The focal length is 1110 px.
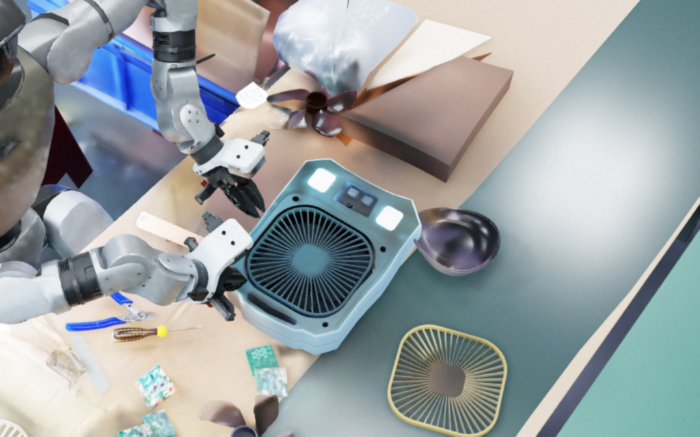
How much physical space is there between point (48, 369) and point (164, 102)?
1.300 ft

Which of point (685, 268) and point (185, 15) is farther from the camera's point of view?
point (685, 268)

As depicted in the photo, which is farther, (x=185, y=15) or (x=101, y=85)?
(x=101, y=85)

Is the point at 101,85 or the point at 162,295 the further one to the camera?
the point at 101,85

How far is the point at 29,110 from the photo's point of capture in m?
1.356

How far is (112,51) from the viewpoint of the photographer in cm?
206.4

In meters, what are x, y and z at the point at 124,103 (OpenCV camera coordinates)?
(-0.451, -0.230, 2.214)

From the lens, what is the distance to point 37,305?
1.306 metres

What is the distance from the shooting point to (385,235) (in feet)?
5.248

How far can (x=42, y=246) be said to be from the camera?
1.671m

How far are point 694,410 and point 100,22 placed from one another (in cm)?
95.7

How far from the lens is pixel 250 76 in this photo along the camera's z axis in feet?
6.347

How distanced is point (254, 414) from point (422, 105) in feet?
1.872

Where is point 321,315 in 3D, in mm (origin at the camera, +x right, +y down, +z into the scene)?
(-39, 133, 1520)

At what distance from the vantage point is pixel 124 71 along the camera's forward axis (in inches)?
83.28

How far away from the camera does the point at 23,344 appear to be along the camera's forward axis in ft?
4.946

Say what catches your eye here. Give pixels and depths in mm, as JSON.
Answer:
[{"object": "plastic bag", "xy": [333, 59], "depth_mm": 1775}, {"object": "green circuit board", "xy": [256, 359], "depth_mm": 1530}, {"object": "fan grille", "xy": [451, 387], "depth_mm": 1520}, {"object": "flat brown box", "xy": [392, 123], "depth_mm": 1721}, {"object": "blue grey fan", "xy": [313, 302], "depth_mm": 1554}]

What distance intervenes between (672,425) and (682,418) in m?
0.019
